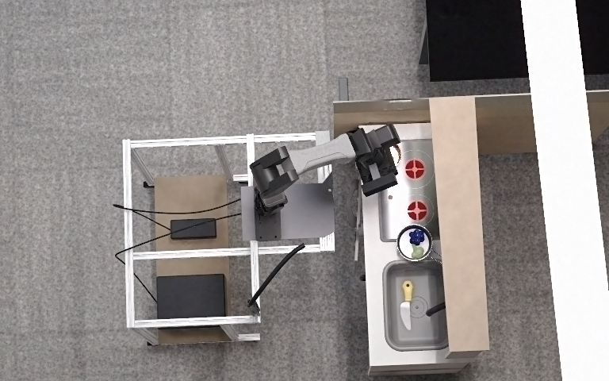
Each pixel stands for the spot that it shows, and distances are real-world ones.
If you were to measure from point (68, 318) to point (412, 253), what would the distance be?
1260 mm

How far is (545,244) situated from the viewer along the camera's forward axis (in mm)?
5141

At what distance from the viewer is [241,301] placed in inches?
202.02

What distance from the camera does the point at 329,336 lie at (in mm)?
5108

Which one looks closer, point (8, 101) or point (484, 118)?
point (484, 118)

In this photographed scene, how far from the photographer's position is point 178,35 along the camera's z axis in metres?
5.28

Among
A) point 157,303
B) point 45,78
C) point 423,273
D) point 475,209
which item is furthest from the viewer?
point 45,78

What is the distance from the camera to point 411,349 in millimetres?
4411

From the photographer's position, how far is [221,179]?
5.11 metres

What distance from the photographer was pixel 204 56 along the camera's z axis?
526.5 centimetres

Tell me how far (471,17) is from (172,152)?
1.15 m

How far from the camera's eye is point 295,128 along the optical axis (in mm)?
5220

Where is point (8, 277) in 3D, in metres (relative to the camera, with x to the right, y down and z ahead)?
(-0.925, 0.271, 5.159)

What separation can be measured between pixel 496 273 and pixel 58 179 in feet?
4.61

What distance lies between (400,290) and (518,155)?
2.900ft

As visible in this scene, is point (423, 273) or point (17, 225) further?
point (17, 225)

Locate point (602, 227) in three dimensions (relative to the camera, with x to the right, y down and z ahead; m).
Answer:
(0.928, 0.115, 5.147)
